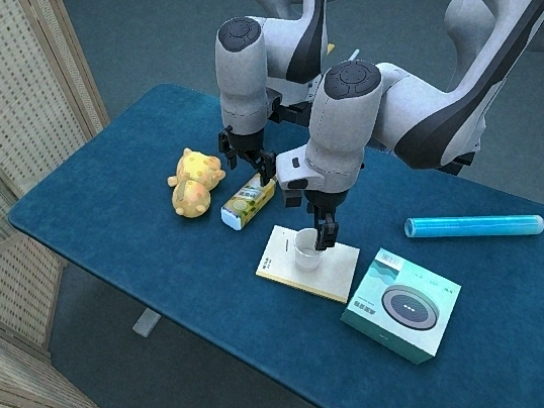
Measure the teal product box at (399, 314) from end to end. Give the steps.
Actual size ≈ 17.4 cm
Opposite edges: (383, 344), (425, 268)
Apparent size = √((425 - 383)² + (344 - 268)²) = 87 px
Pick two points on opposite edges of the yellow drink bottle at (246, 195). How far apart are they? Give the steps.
Actual size ≈ 6.8 cm
Opposite edges: (240, 189), (259, 208)
Apparent size = √((259 - 240)² + (208 - 189)²) = 27 px
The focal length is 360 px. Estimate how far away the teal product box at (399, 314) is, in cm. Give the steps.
Distance from the camera = focal length × actual size / apparent size = 360 × 17.4 / 87 = 72.0 cm
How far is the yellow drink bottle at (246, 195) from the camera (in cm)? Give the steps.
Distance from the camera = focal length × actual size / apparent size = 360 × 6.8 / 27 = 90.7 cm
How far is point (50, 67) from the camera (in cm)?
139.5
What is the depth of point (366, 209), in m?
0.922
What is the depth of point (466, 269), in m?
0.814
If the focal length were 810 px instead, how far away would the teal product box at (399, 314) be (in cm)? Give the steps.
Distance from the camera = focal length × actual size / apparent size = 810 × 17.4 / 87 = 162.0 cm
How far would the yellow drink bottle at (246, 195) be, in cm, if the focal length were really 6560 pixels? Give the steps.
Distance from the camera = focal length × actual size / apparent size = 6560 × 6.8 / 27 = 1652.1 cm
